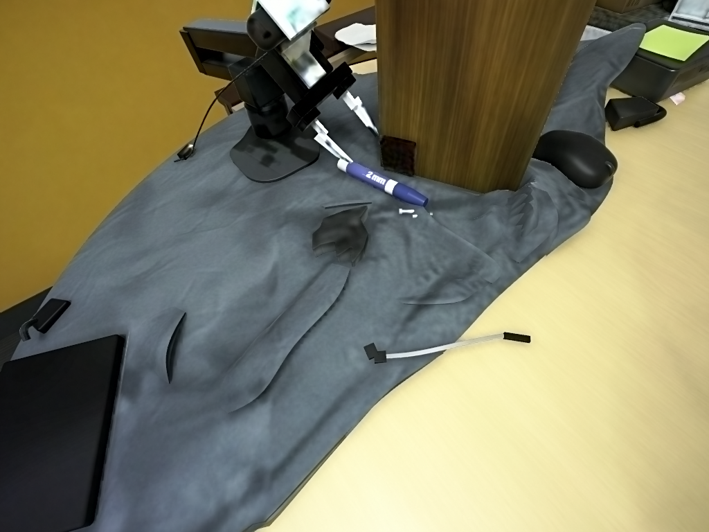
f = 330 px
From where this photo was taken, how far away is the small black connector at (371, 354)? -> 29.4 cm.
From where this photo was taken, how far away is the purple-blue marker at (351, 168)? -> 42.5 cm.
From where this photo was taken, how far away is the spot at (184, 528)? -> 23.7 cm.
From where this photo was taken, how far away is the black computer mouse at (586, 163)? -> 37.3 cm.
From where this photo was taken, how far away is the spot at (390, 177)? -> 42.6 cm.
